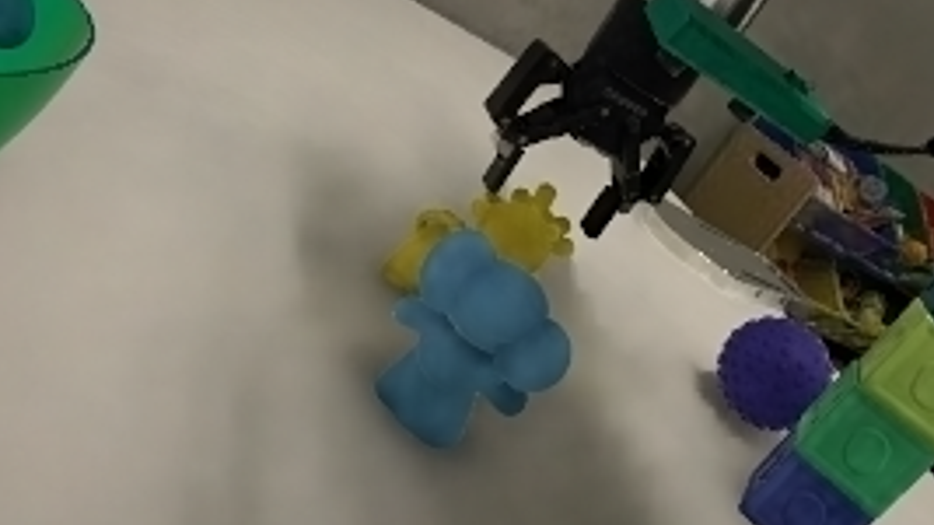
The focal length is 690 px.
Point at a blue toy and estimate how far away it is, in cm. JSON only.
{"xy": [494, 355], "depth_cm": 29.0}
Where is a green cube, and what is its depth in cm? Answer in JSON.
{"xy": [886, 467], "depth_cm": 37.4}
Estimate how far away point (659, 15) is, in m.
0.36
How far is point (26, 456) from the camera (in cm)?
19.9
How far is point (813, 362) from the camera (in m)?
0.49
